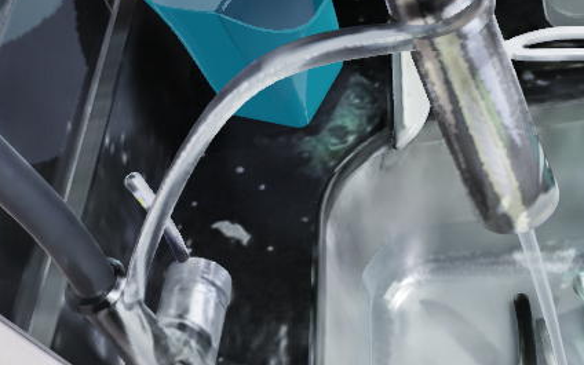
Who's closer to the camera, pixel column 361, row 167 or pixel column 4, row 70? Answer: Pixel column 361, row 167 and pixel column 4, row 70 differ in depth, and the closer of them is pixel column 4, row 70.
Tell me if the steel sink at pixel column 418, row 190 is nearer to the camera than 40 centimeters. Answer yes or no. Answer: no
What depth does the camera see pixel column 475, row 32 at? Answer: Seen from the camera, pixel column 475, row 32 lies at a depth of 25.4 centimeters.
